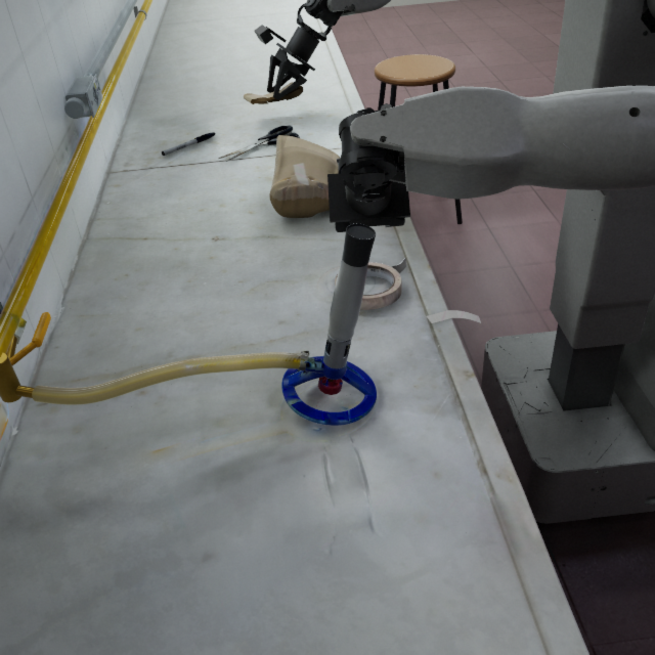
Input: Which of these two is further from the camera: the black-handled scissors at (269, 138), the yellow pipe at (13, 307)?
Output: Measured from the camera, the farther of the black-handled scissors at (269, 138) and the yellow pipe at (13, 307) is the black-handled scissors.
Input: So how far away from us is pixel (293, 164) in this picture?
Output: From where the picture was taken, pixel (293, 164) is about 120.8 cm away.
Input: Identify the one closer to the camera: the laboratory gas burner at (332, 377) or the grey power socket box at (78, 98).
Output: The nearer to the camera, of the laboratory gas burner at (332, 377) and the grey power socket box at (78, 98), is the laboratory gas burner.
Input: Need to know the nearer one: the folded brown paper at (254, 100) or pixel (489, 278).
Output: Of the folded brown paper at (254, 100) and pixel (489, 278), the camera is closer to the folded brown paper at (254, 100).
